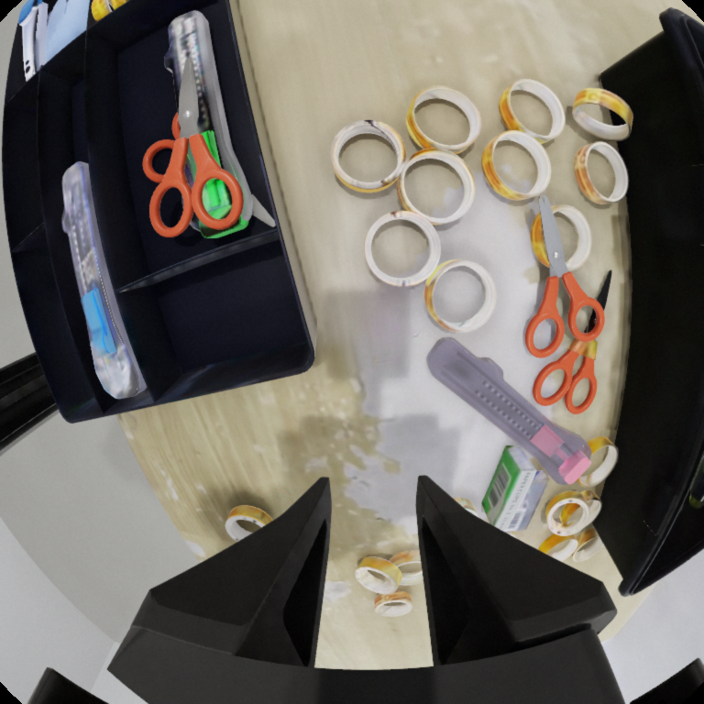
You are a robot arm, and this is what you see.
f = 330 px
I want to know how far the point at 500,181 is from the camera.
A) 24.1 cm
B) 4.3 cm
C) 13.5 cm
D) 7.6 cm
C) 13.5 cm
Is the orange scissors at pixel 196,139 at less than 5 cm from the camera?
A) No
B) Yes
A) No
How far away does the point at 539,258 sit from the point where this was shot?
A) 28.5 cm
B) 15.4 cm
B) 15.4 cm
Which one is closer to the lens, the point at 417,575 or the point at 626,133, in this image?
A) the point at 626,133
B) the point at 417,575
A) the point at 626,133
